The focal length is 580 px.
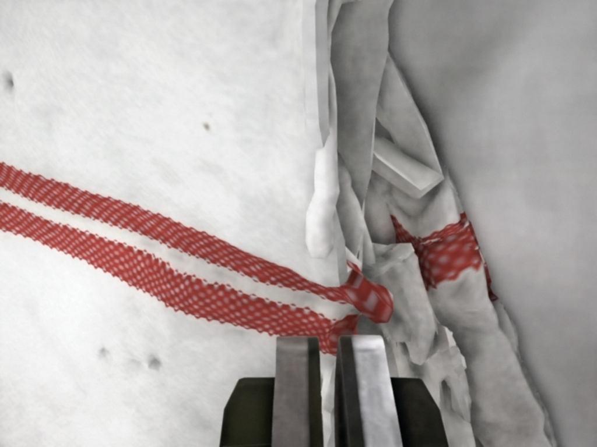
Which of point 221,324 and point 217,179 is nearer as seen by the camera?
point 217,179

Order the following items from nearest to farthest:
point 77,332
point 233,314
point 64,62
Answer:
point 64,62 → point 233,314 → point 77,332

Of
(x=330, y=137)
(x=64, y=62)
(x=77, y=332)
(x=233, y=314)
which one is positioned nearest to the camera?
(x=330, y=137)

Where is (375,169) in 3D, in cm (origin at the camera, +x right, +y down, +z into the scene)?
(1.4, -1.0, 10.9)

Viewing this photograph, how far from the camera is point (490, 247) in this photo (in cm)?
12.8

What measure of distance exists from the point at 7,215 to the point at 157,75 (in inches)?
3.07

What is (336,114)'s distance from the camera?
74 mm

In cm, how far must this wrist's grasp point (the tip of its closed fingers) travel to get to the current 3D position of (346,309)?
2.0

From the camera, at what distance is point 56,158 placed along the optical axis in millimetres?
114

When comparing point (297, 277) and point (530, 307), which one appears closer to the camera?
point (297, 277)

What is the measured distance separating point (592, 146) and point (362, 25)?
51 millimetres

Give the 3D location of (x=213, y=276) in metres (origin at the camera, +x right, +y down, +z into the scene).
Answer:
(-0.017, 0.011, 0.118)

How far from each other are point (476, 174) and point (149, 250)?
0.233 feet

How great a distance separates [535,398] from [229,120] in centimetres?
11.0

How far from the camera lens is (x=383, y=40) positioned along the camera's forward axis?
0.089m

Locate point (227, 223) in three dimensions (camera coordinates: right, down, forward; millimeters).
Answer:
(-12, 0, 98)

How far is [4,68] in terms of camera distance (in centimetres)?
11.3

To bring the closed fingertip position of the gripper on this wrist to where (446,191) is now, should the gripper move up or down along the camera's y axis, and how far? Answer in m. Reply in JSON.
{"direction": "up", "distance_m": 0.031}

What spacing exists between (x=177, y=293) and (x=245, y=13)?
0.070 meters

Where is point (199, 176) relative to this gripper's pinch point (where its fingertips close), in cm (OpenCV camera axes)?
(-2.1, -3.2, 0.0)

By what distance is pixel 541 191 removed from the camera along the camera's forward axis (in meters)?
0.116

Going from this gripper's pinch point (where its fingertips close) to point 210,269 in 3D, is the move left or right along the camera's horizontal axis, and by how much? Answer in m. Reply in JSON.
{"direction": "left", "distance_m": 0.022}

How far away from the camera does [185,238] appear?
114mm

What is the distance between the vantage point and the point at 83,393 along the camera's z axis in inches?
6.25

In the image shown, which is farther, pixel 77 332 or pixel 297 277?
pixel 77 332

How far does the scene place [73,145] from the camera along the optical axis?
4.27 inches

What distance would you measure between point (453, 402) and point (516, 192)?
0.191 ft
